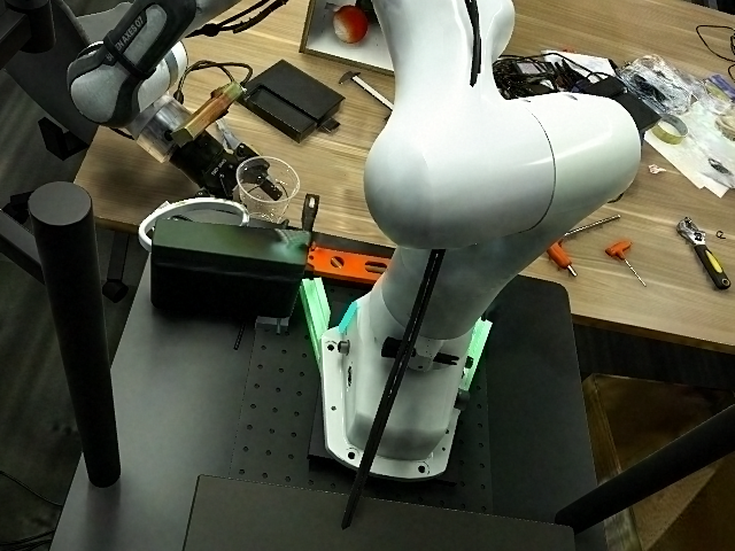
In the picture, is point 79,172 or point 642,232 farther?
point 642,232

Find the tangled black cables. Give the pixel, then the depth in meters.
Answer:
(520,91), 1.478 meters

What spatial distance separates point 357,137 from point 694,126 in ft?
2.831

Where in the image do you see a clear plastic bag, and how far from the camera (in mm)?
[660, 85], 1651 mm

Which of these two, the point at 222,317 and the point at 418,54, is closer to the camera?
the point at 418,54

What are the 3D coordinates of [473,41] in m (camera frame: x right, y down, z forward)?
(0.078, -0.172, 0.496)

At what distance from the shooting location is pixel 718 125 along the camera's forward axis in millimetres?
1621

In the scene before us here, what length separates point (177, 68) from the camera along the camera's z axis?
0.942 m

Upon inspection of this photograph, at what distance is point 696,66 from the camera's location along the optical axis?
5.834 ft

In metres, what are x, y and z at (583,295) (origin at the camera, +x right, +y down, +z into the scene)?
(0.386, 0.036, 1.199)

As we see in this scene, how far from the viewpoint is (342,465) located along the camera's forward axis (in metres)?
0.740

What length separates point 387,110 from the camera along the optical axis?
1.352 meters

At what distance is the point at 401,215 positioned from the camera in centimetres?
49.1

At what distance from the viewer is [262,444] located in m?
0.750

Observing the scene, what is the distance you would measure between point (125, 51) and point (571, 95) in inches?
21.20

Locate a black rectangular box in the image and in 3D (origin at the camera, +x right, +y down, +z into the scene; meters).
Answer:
[178,268], at (-0.209, -0.008, 0.745)

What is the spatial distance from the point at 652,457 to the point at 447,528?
0.686 ft

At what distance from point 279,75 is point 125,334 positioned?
2.251ft

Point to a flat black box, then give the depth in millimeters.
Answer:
(289, 103), 1260 millimeters

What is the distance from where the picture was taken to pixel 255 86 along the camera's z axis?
4.133 ft

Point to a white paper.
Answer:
(696, 156)
